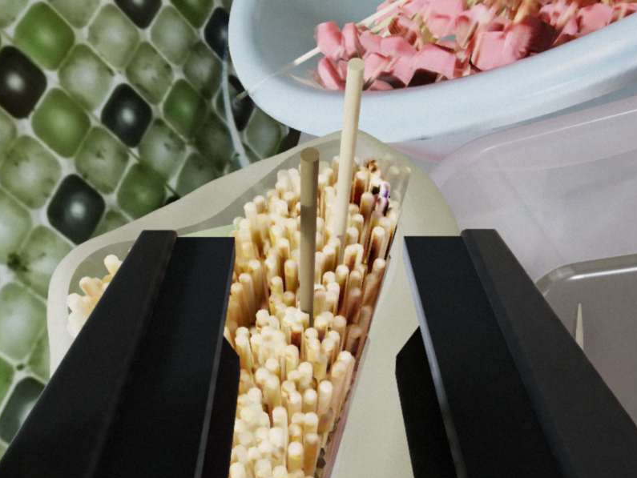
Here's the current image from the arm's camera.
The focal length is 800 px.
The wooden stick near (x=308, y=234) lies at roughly 12.2 cm from the camera.
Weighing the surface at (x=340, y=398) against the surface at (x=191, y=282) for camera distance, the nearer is the surface at (x=191, y=282).
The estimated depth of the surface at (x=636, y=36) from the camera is 23.2 cm.
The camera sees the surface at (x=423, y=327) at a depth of 8.6 cm.
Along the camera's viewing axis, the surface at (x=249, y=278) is 15.1 cm out.
